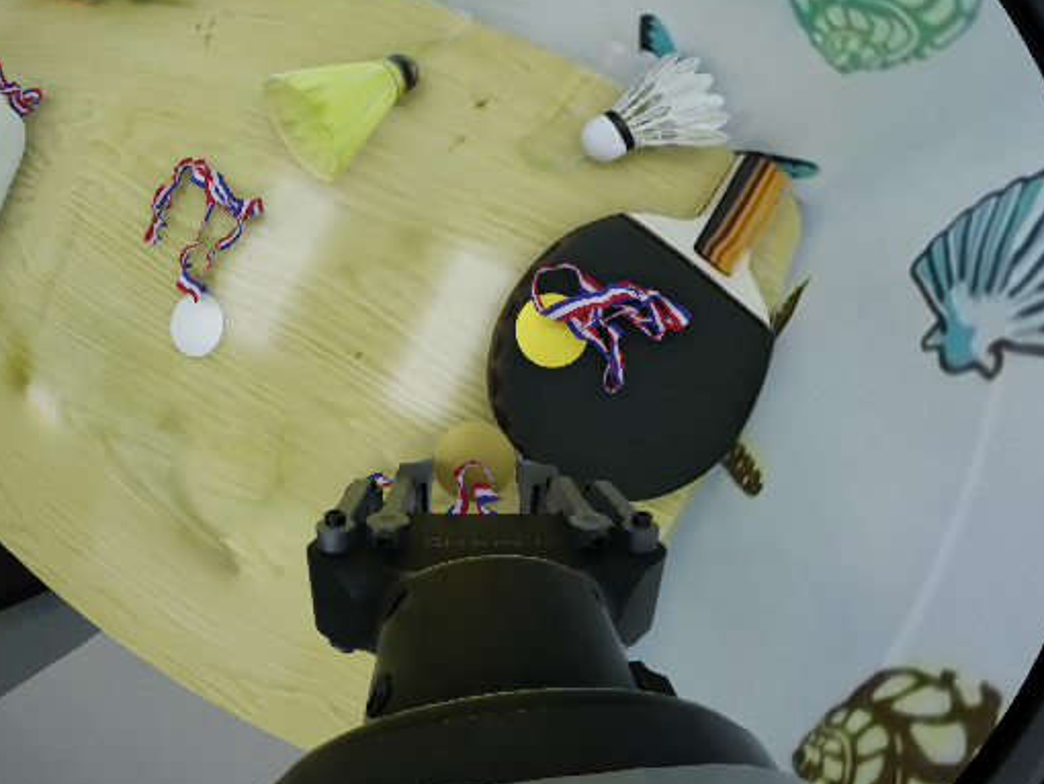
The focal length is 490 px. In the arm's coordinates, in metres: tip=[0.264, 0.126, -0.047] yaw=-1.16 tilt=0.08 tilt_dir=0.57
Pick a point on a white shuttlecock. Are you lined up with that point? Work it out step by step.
White shuttlecock: at (617, 140)
Where the gripper would land: (471, 445)
Offset right in the image ≈ 0.076 m
Offset up in the image ≈ 0.173 m
Image right, in the arm's axes = (cos(yaw), sin(yaw)) = (cos(-1.16), sin(-1.16)) = (0.399, -0.917)
Image up, in the arm's axes = (-sin(yaw), cos(yaw)) = (0.917, 0.399)
Move = offset right × image right + offset up × image up = 0.076 × (0.399, -0.917) + 0.173 × (0.917, 0.399) = (0.189, -0.001) m
Target = tip + move = (0.264, 0.126) + (0.189, -0.001) = (0.453, 0.125) m
Distance to move = √(0.189² + (-0.001)²) = 0.189 m
Lined up (within 0.02 m)? 0.189 ≥ 0.02, so no
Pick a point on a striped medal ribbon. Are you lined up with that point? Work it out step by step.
Striped medal ribbon: at (220, 189)
Where the gripper would land: (471, 445)
Offset right in the image ≈ -0.156 m
Offset up in the image ≈ 0.152 m
Image right, in the arm's axes = (cos(yaw), sin(yaw)) = (cos(-1.16), sin(-1.16)) = (0.399, -0.917)
Image up, in the arm's axes = (-sin(yaw), cos(yaw)) = (0.917, 0.399)
Move = offset right × image right + offset up × image up = -0.156 × (0.399, -0.917) + 0.152 × (0.917, 0.399) = (0.077, 0.204) m
Target = tip + move = (0.264, 0.126) + (0.077, 0.204) = (0.341, 0.330) m
Distance to move = √(0.077² + 0.204²) = 0.218 m
Lined up (within 0.02 m)? 0.218 ≥ 0.02, so no
